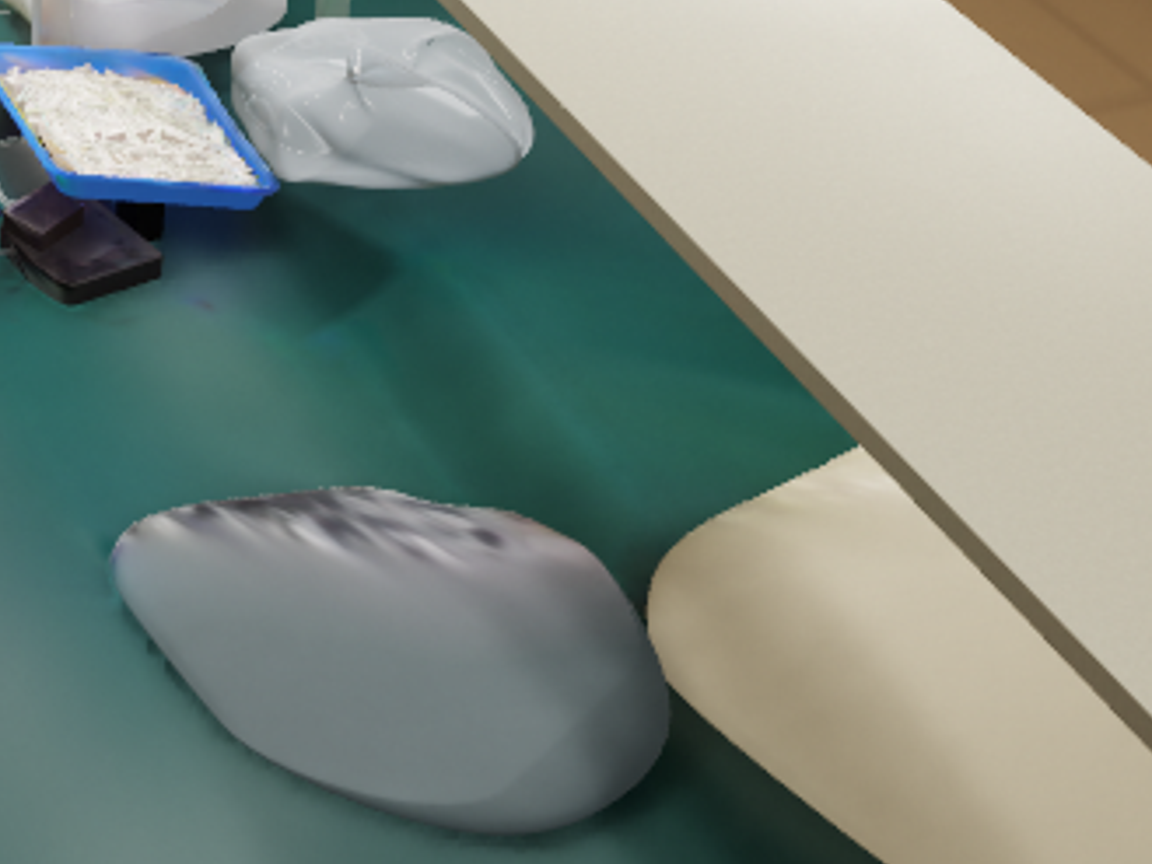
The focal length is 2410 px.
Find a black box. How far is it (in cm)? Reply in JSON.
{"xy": [82, 236], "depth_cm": 236.8}
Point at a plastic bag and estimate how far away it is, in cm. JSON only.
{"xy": [369, 89], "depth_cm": 243.3}
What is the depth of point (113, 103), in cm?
252.7
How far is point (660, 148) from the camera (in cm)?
163.5
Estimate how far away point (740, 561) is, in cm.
204.4
